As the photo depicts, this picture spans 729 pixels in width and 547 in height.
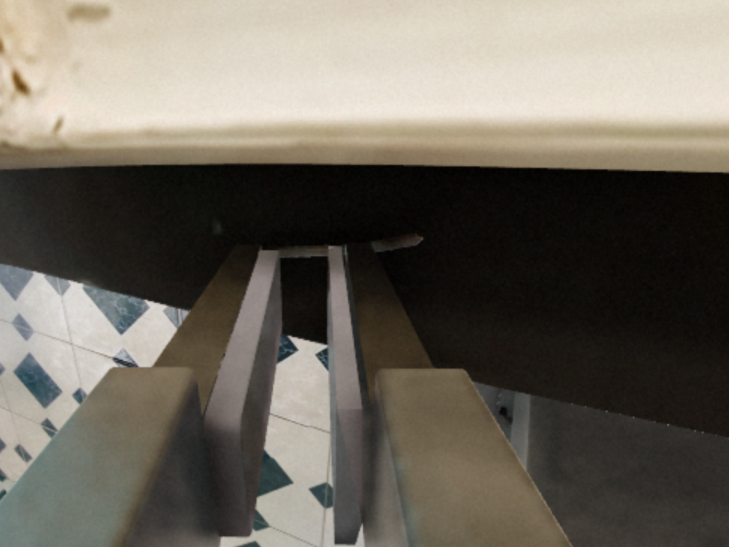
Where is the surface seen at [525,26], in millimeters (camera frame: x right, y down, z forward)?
(14, -23, 48)

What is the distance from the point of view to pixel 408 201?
85 mm

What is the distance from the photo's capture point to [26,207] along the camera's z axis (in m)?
0.11

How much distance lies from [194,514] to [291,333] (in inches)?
2.76

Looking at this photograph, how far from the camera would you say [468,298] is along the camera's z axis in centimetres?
8.8

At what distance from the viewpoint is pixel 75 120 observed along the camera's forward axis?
0.06 m

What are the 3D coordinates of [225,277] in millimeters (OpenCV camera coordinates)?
(-20, 1, 61)

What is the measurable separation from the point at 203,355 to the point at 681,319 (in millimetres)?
72

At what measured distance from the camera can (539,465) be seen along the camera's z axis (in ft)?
1.00

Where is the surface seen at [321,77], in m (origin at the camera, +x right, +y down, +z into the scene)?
(-0.006, -0.021, 0.053)

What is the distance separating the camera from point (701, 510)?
0.907ft

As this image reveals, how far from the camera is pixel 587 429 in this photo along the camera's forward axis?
33.4 cm

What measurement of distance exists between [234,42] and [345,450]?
0.159 feet

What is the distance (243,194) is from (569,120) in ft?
0.21

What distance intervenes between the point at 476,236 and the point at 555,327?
0.02 meters

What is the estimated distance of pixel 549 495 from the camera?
279mm

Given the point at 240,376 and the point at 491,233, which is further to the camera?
the point at 491,233

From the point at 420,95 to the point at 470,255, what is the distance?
4.0cm

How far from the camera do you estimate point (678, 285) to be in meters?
0.08
